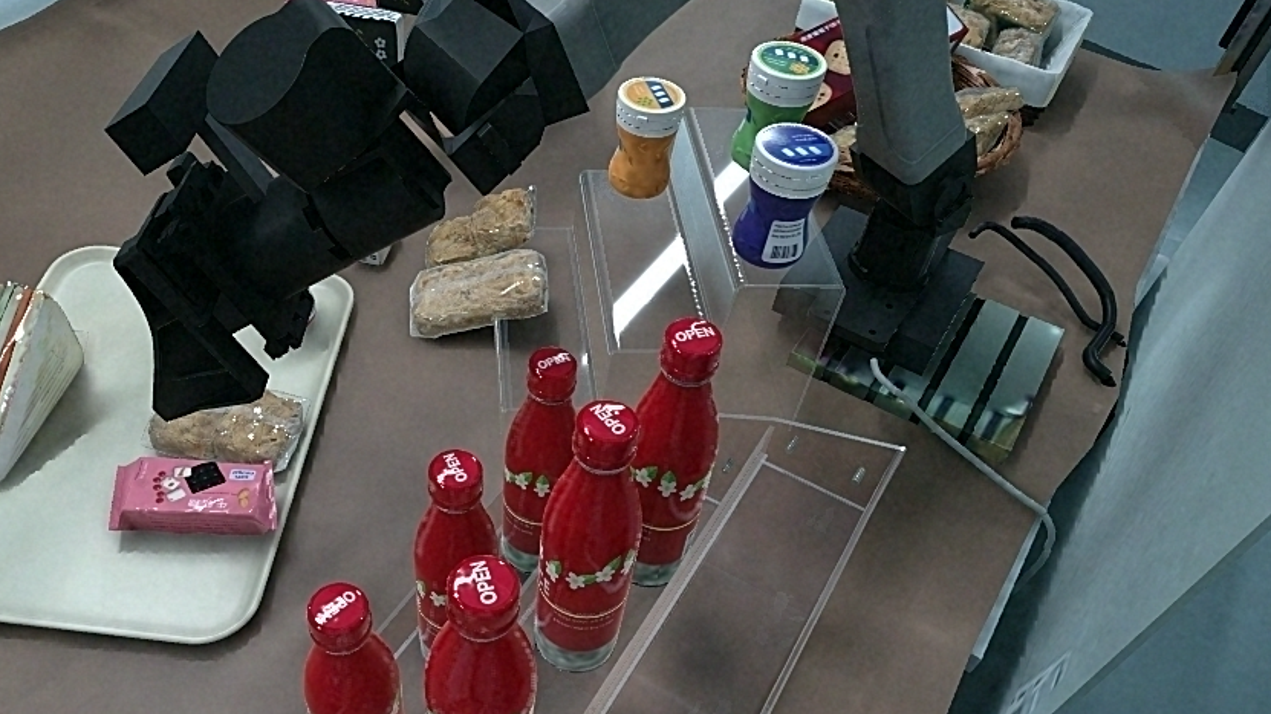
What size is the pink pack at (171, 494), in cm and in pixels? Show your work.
True span: about 11.9 cm
Endpoints: (113, 493), (275, 498)
Apparent span = sqrt((275 - 113)^2 + (498 - 493)^2) = 162 px
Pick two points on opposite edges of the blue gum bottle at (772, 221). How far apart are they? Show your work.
True span: about 4.9 cm
Endpoints: (740, 212), (808, 232)
Apparent span = sqrt((808 - 740)^2 + (232 - 212)^2) = 71 px
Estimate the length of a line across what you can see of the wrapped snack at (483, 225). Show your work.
True span: about 10.5 cm
Endpoints: (428, 240), (536, 212)
Apparent span = sqrt((536 - 428)^2 + (240 - 212)^2) = 112 px
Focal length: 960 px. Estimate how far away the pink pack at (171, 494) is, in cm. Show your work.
Depth = focal length * true span / apparent span = 960 * 11.9 / 162 = 70.5 cm
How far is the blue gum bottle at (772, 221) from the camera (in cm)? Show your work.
Depth = focal length * true span / apparent span = 960 * 4.9 / 71 = 66.3 cm
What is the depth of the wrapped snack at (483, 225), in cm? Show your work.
Depth = focal length * true span / apparent span = 960 * 10.5 / 112 = 90.0 cm
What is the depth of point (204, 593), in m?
0.650
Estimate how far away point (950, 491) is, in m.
0.754
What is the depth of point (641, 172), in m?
0.796
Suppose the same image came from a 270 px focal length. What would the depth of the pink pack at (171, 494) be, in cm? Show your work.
Depth = focal length * true span / apparent span = 270 * 11.9 / 162 = 19.8 cm
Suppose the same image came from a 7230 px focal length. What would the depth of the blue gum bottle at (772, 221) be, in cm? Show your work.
Depth = focal length * true span / apparent span = 7230 * 4.9 / 71 = 499.0 cm
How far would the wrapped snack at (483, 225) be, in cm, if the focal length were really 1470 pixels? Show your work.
Depth = focal length * true span / apparent span = 1470 * 10.5 / 112 = 137.8 cm
